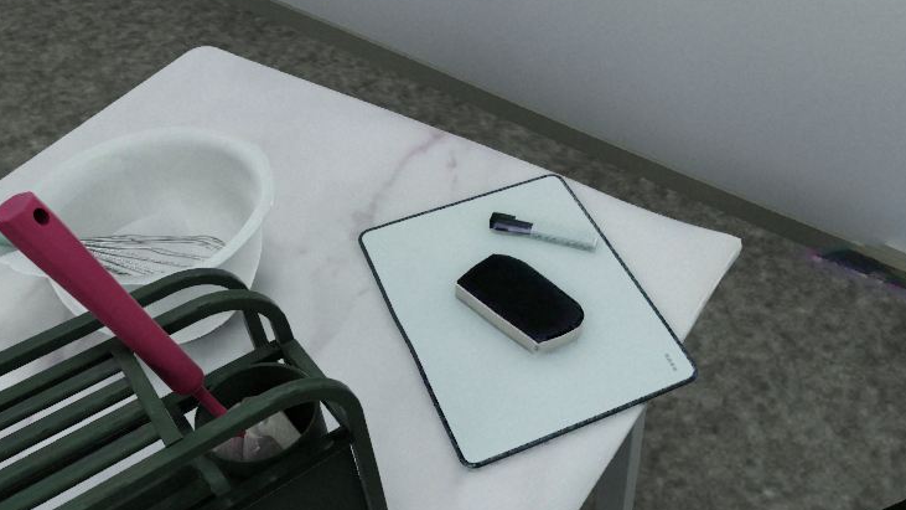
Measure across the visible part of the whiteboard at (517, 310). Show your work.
Actual size ~ 22.7 cm
Endpoints: (412, 358), (624, 263)
Apparent size = sqrt((624 - 412)**2 + (358 - 263)**2) = 232 px
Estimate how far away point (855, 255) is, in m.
1.864
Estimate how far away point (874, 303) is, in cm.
181.4
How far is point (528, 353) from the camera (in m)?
0.839
